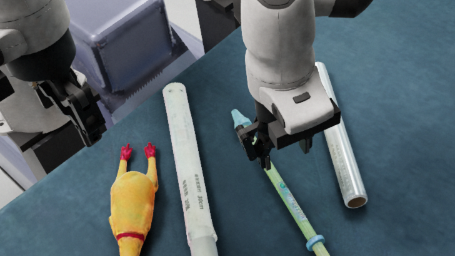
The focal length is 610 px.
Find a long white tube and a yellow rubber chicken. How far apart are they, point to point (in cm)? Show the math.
Long white tube: at (194, 215), depth ≈ 96.0 cm
Yellow rubber chicken: at (141, 186), depth ≈ 97.3 cm
Offset in the image plane ≈ 9.6 cm
Depth offset = 97.3 - 96.0 = 1.3 cm
Total distance = √(offset in the image plane² + depth offset²) = √(9.6² + 1.3²) = 9.7 cm
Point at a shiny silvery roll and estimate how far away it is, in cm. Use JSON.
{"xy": [349, 176], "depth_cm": 100.1}
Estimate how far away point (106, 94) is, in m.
1.364
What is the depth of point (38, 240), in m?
0.980
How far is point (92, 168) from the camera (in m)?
1.070
